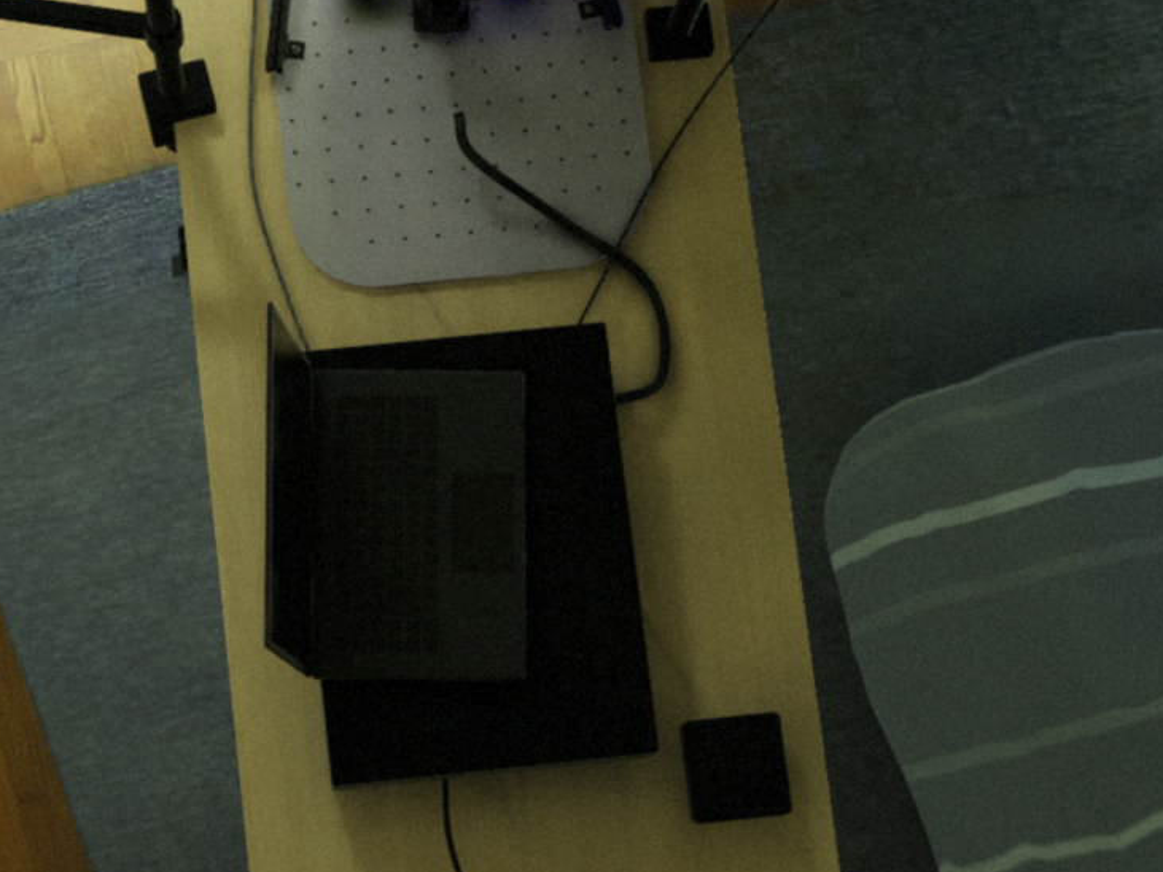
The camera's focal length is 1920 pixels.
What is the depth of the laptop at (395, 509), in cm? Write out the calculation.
Actual span ≈ 33.8 cm
Opposite edges: (394, 679), (397, 370)
Span in the image = √((397 - 394)² + (679 - 370)²) = 309 px
Depth = focal length · actual span / span in the image = 1920 · 33.8 / 309 = 210.0 cm
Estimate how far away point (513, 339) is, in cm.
211.6
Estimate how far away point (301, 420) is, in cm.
201.1
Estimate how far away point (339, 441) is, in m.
2.082
